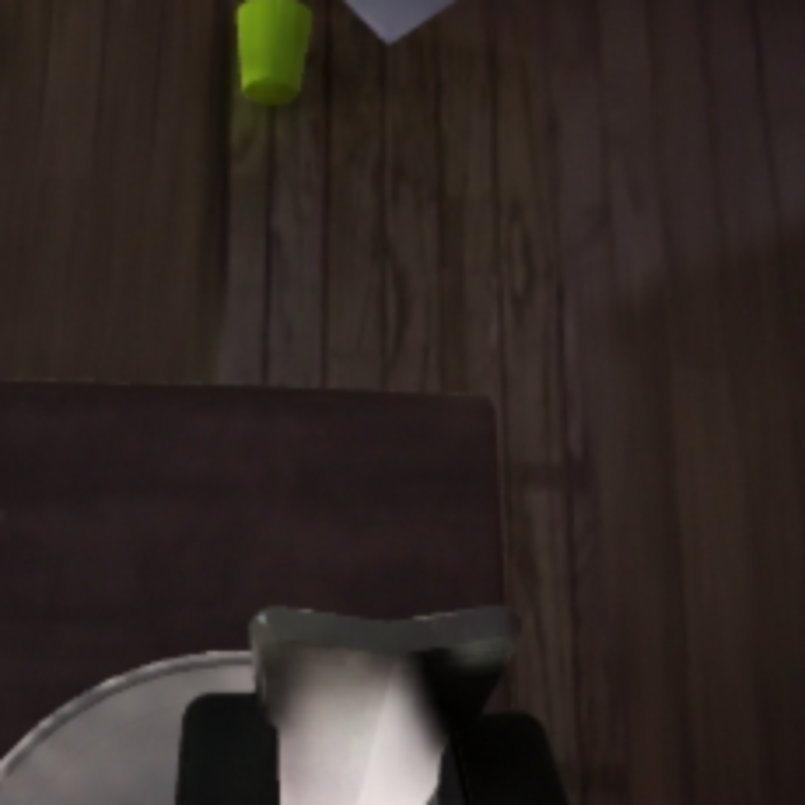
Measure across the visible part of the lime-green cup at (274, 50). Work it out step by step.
Actual span ≈ 6.9 cm
Edge pixels: (238, 50), (307, 50)
Apparent span = 307 − 238 = 69 px
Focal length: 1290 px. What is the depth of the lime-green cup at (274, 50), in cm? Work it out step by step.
Depth = focal length × actual span / apparent span = 1290 × 6.9 / 69 = 129.0 cm
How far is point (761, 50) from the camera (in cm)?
136.1
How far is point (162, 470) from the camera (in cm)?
40.8
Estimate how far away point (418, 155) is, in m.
1.308
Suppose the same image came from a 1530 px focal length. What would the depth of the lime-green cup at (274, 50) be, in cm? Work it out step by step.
Depth = focal length × actual span / apparent span = 1530 × 6.9 / 69 = 153.0 cm
